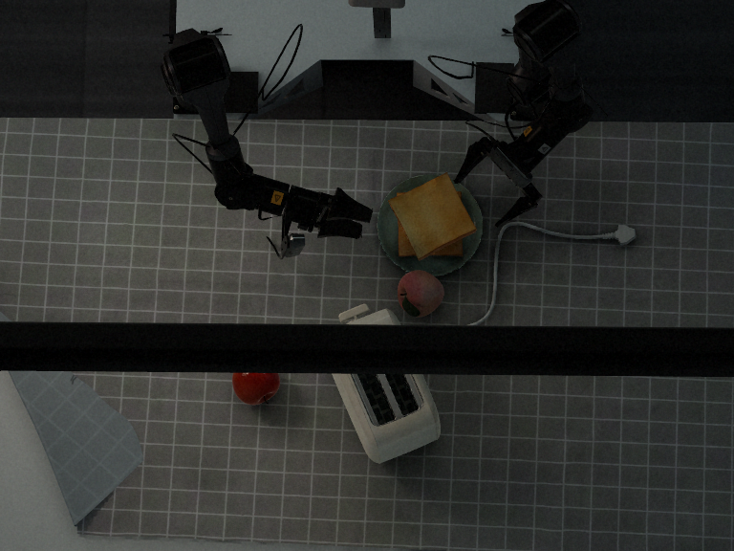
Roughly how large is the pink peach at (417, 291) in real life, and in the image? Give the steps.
Real size ≈ 7.8 cm
Endpoints: (402, 276), (434, 308)
Size in pixels = √((434 - 402)² + (308 - 276)²) = 45 px
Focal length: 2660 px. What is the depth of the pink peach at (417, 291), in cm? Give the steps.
Depth = focal length · real size / size in pixels = 2660 · 7.8 / 45 = 461.1 cm
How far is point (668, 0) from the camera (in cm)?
554.2
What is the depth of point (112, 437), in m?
4.563
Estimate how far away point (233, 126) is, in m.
4.700
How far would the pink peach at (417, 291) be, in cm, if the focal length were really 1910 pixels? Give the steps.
Depth = focal length · real size / size in pixels = 1910 · 7.8 / 45 = 331.1 cm
